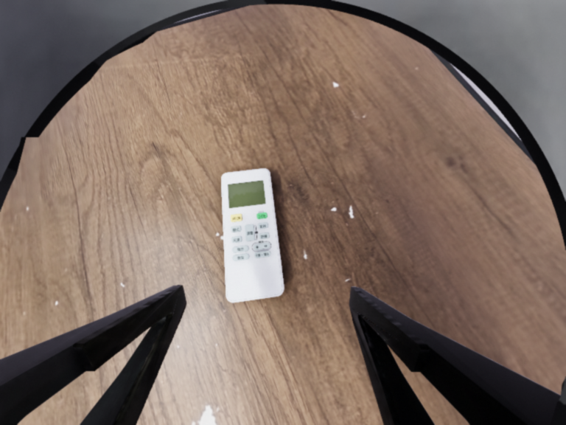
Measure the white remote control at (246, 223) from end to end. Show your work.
Real size ~ 12.8 cm
Edge pixels: (240, 171), (255, 299)
Apparent size = sqrt((255 - 240)**2 + (299 - 171)**2) = 129 px
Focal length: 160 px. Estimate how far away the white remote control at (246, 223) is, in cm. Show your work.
Distance from the camera = focal length * real size / apparent size = 160 * 12.8 / 129 = 15.9 cm
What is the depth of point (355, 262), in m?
0.174
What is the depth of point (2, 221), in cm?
18.1
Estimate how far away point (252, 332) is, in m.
0.157
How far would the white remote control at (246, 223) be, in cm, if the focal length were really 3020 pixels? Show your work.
Distance from the camera = focal length * real size / apparent size = 3020 * 12.8 / 129 = 299.7 cm
